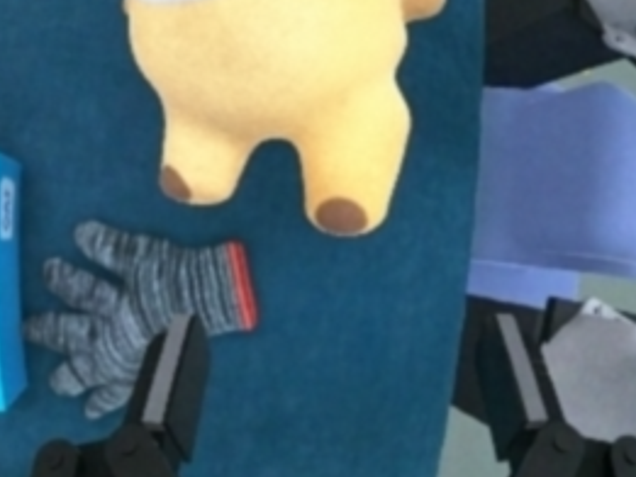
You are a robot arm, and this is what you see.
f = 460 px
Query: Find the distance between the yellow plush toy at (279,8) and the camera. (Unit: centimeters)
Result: around 13.9 centimeters
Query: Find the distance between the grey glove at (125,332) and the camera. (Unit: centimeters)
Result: around 29.8 centimeters
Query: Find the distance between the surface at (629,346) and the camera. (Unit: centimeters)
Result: around 35.2 centimeters
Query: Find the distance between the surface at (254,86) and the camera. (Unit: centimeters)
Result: around 16.0 centimeters
